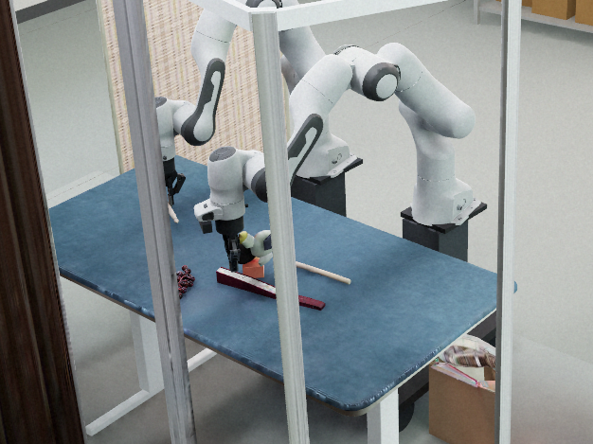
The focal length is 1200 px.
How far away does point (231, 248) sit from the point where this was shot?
3.2 m
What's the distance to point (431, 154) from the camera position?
3.4 m
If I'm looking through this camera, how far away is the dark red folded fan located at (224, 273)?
3.3 m
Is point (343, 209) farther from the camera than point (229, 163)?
Yes
